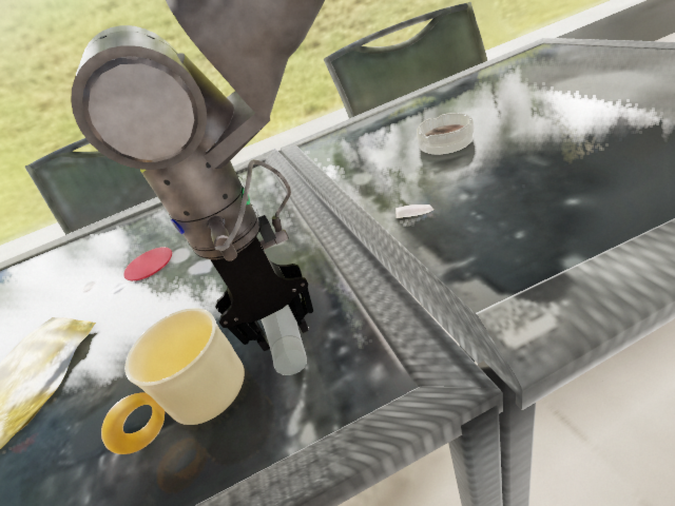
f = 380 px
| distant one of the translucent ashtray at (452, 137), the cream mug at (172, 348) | The translucent ashtray |
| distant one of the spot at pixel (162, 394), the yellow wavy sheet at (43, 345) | The yellow wavy sheet at (43, 345) |
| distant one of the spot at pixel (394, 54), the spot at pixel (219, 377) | The spot at pixel (394, 54) |
